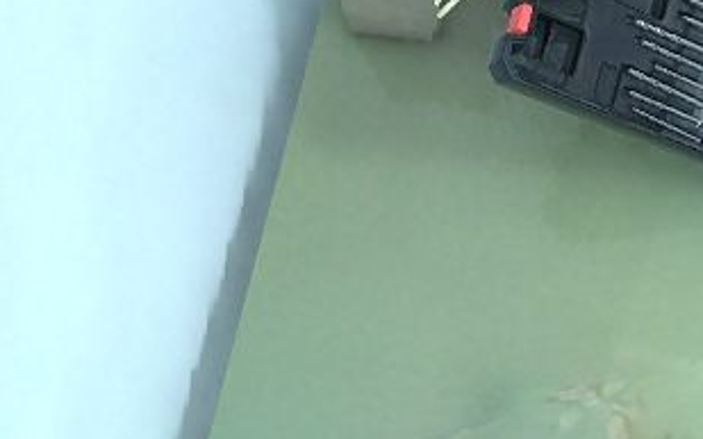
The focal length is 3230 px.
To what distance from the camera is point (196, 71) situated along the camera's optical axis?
2653 millimetres

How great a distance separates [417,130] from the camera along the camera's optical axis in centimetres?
278.0

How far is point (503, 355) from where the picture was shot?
8.810 ft

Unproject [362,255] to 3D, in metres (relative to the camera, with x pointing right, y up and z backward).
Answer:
(0.010, -0.031, -2.745)

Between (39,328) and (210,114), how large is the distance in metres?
0.36

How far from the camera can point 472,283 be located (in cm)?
271.6

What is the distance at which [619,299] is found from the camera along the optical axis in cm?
268.5

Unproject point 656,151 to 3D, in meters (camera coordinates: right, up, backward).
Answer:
(0.257, 0.058, -2.730)

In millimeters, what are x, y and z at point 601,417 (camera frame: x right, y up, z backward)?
(205, -162, -2648)

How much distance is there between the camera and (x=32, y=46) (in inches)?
90.51

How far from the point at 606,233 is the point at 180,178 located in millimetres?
360

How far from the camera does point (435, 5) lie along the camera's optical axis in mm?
2745

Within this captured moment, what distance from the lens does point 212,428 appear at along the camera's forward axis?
271.0 cm

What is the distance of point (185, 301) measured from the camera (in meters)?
2.72

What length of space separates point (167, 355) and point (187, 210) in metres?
0.12
